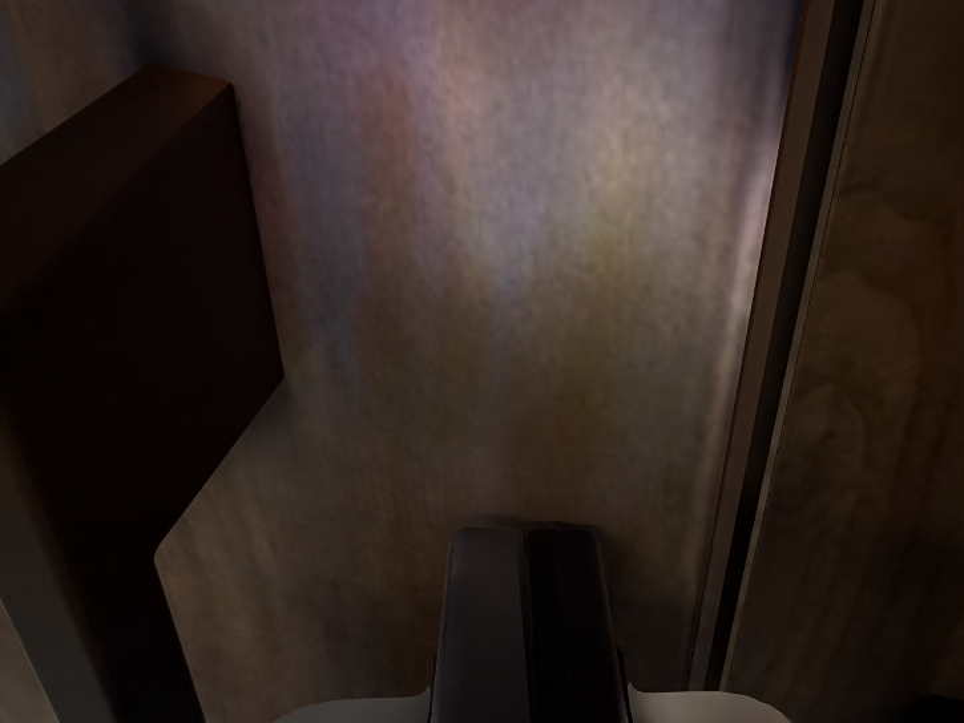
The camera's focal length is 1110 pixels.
I can touch pixel (890, 669) with my fingertips by moving 8 cm right, 8 cm down and 12 cm forward.
